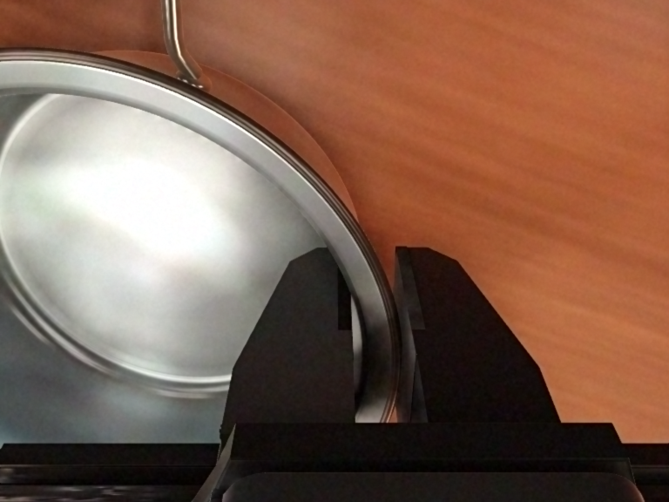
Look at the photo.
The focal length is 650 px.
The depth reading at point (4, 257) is 14.2 centimetres.
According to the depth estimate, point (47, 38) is 11.8 centimetres from the camera.
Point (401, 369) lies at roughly 10.4 centimetres from the camera.
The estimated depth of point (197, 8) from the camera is 11.2 centimetres.
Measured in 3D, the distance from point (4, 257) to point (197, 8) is 7.1 centimetres.
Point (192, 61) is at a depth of 9.1 centimetres.
